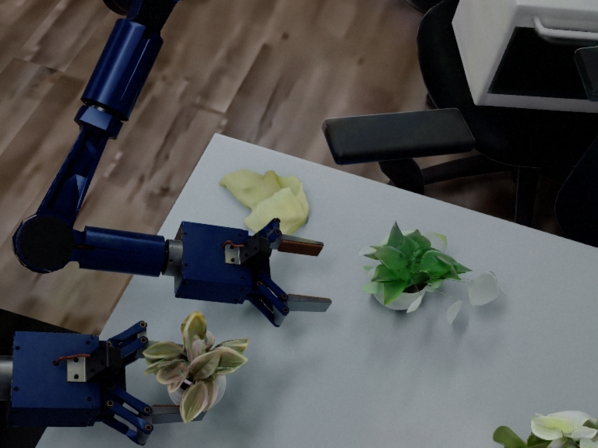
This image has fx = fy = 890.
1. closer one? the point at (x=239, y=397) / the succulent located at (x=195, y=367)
The succulent located at (x=195, y=367)
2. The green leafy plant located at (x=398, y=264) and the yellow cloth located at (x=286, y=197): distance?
0.20 m
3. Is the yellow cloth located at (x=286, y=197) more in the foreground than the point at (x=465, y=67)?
Yes
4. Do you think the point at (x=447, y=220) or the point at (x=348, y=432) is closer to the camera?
The point at (x=348, y=432)
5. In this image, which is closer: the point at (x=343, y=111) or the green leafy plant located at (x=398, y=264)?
The green leafy plant located at (x=398, y=264)
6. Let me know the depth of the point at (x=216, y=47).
2.51 m
